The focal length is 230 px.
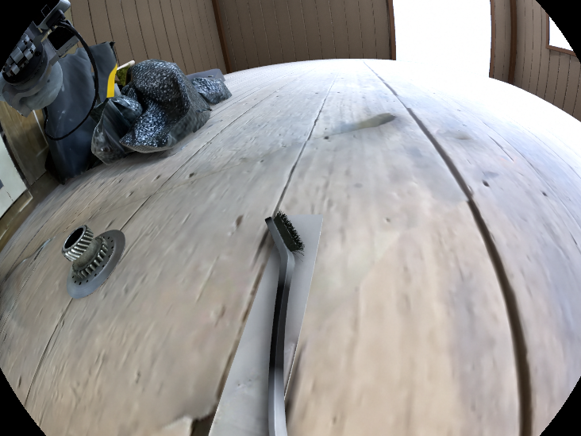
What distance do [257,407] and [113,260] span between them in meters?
0.21

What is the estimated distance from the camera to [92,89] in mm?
434

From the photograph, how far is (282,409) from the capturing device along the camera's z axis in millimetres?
87

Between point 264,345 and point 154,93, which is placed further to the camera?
point 154,93

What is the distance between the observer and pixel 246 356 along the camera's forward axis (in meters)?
0.12

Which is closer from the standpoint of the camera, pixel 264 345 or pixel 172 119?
pixel 264 345

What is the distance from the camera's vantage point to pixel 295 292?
5.76 inches

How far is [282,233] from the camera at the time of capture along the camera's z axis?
0.556 ft

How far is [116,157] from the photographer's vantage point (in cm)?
46.9

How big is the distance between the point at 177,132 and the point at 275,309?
1.428 feet

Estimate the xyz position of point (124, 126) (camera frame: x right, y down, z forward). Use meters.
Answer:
(-0.418, -0.230, 0.428)

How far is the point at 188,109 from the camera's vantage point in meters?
0.43

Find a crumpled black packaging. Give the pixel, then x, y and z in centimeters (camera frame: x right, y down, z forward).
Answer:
(167, 106), at (-30.4, -27.6, 45.2)

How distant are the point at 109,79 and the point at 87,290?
771 millimetres

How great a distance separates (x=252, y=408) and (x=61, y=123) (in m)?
0.81

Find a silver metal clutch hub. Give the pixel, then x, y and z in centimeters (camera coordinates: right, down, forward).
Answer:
[86, 260], at (-22.7, 4.7, 17.5)

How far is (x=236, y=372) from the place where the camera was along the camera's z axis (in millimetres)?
109

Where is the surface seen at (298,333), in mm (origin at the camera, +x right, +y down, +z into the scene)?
(4, 70, 124)

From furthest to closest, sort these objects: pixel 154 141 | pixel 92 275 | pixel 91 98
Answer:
pixel 91 98 → pixel 154 141 → pixel 92 275
